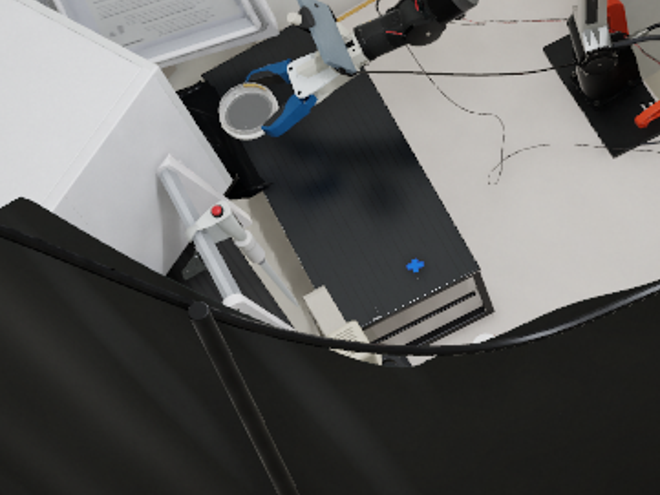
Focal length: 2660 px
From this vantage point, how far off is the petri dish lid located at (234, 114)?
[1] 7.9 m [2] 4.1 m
[2]
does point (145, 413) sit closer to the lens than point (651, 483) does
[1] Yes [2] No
[1]
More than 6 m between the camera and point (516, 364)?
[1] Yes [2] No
[2]
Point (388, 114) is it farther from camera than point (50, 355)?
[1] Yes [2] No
[1]
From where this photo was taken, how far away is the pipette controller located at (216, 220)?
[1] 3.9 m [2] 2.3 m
[1]
